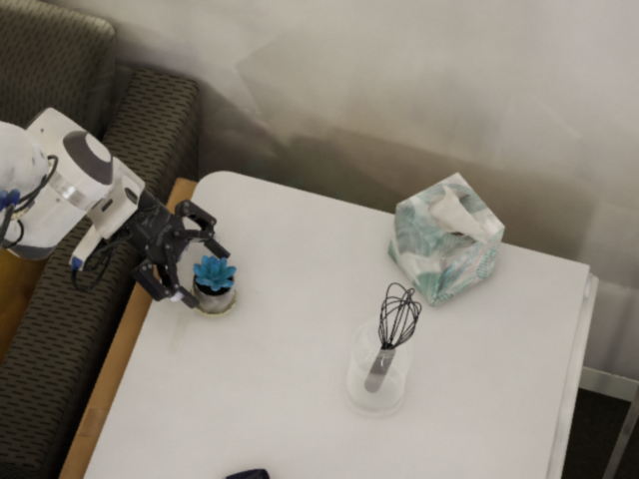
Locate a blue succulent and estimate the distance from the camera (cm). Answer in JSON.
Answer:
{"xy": [213, 296], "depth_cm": 234.3}

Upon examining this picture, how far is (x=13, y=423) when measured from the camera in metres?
2.333

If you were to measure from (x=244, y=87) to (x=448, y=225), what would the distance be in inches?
20.52

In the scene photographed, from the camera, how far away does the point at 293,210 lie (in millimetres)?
2504

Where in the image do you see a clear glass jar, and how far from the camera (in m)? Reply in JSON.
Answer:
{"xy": [375, 397], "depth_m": 2.265}

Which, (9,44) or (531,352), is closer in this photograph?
(531,352)

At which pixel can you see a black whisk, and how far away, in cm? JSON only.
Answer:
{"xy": [398, 341], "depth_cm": 220.2}

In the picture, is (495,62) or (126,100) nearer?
(495,62)

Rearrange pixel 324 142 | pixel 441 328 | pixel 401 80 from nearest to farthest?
pixel 441 328 → pixel 401 80 → pixel 324 142

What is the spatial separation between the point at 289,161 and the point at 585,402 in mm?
777

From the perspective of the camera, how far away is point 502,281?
2457mm

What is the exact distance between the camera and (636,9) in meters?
2.311

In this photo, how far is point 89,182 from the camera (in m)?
2.166

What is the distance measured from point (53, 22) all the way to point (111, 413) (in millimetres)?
679

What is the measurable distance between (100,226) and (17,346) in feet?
0.901

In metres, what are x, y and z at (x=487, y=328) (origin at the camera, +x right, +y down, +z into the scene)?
(0.245, 0.130, 2.410)

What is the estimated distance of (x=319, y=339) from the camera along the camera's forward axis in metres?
2.381

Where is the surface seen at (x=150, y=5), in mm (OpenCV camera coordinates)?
(-265, -367, 2592)

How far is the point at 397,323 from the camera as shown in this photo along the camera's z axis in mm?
2201

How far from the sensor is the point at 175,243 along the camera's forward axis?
2340 mm
